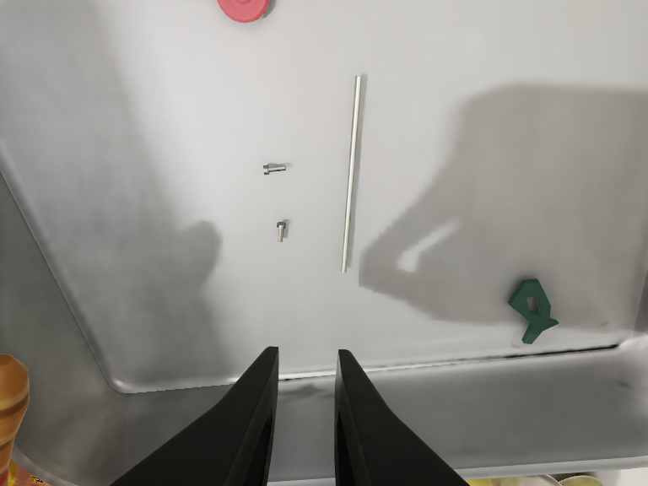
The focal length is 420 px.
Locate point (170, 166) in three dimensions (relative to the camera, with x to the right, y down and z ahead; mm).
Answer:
(-47, -24, 131)

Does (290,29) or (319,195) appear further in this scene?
(319,195)

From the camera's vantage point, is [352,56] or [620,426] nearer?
[352,56]

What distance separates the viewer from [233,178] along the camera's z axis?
0.13m

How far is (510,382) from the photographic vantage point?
0.509 ft

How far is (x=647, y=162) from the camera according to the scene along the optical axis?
0.13 metres

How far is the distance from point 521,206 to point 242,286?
0.10 meters

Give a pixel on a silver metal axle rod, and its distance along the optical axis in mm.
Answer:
[352, 171], 126 mm

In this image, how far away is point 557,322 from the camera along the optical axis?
14.9 centimetres

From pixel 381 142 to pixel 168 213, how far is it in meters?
0.07

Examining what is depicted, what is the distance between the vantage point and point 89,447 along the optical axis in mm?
158

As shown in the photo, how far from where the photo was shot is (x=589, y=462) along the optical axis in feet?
0.45

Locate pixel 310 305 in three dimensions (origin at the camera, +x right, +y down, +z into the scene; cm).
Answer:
(-0.5, 2.2, 15.3)

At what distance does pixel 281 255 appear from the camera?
0.14m

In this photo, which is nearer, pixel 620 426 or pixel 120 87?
pixel 120 87

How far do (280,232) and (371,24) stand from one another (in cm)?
6.6

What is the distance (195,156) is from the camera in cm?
12.9

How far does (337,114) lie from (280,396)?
4.25 inches
